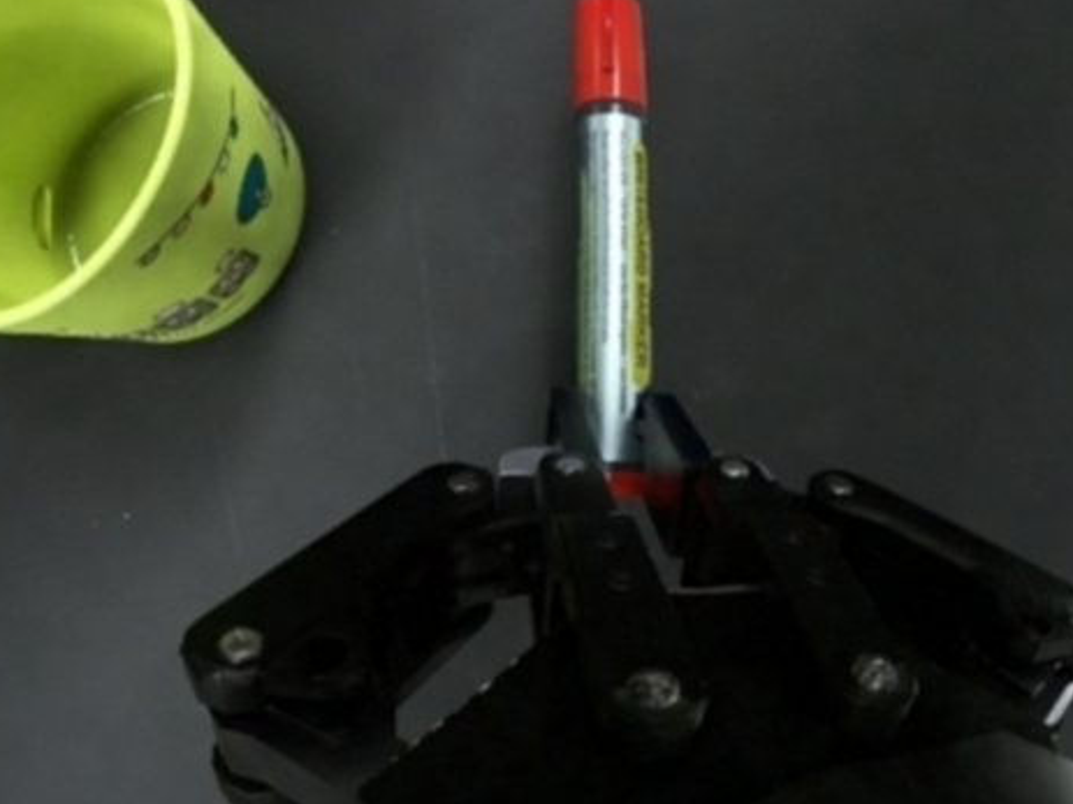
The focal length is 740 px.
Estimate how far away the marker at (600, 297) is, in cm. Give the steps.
True size ~ 1.8 cm
Opposite edges: (573, 297), (651, 297)
Size in the image = 651 - 573 = 78 px
Depth = focal length * true size / size in the image = 740 * 1.8 / 78 = 17.1 cm
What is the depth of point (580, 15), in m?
0.167
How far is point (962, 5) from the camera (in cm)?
20.4
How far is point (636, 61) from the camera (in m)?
0.163
